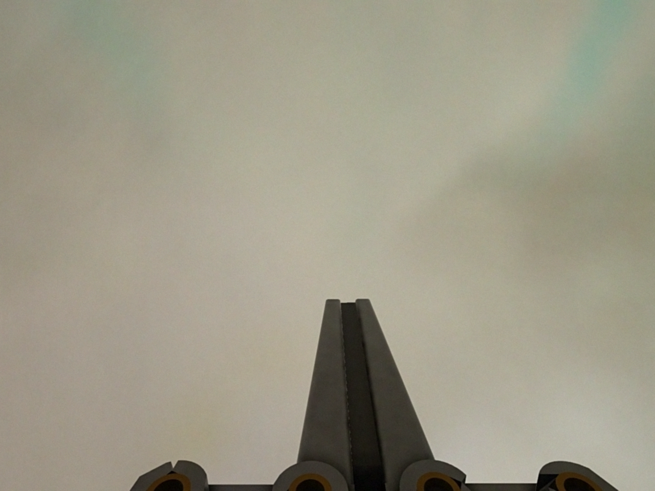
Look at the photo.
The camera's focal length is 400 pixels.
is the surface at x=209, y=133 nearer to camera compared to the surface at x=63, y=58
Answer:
Yes
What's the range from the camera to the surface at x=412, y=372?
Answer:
410 millimetres
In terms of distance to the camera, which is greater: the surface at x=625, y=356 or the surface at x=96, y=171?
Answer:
The surface at x=96, y=171
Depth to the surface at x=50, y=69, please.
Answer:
806 millimetres
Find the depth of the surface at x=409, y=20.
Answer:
479 millimetres
